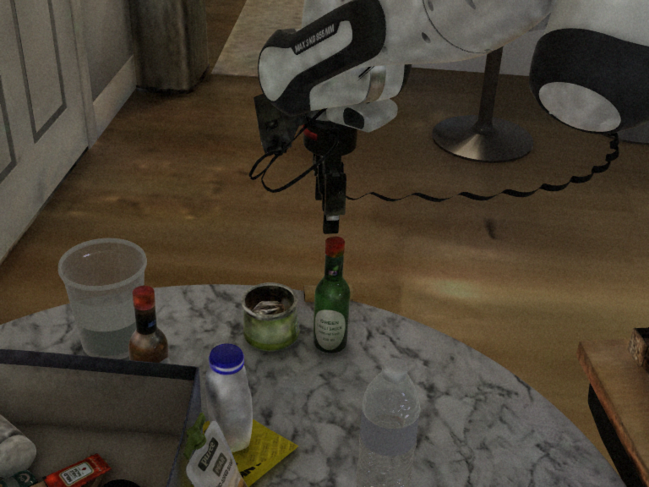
Estimate the camera's range to the yellow packet at 246,462.
A) 53.0 cm
B) 105.7 cm
=> B
Quick one: depth of the clear plastic water bottle at 387,453?
A) 95.3 cm
B) 58.0 cm
=> A
Compute the depth of the green bottle at 324,324 in camera coordinates.
A) 78.7 cm
B) 185.5 cm
C) 120.8 cm
D) 51.3 cm
=> C
Compute the norm of the vector from the white bottle at 237,403 to the clear plastic water bottle at 387,453.
A) 18.7 cm
B) 30.5 cm
=> A
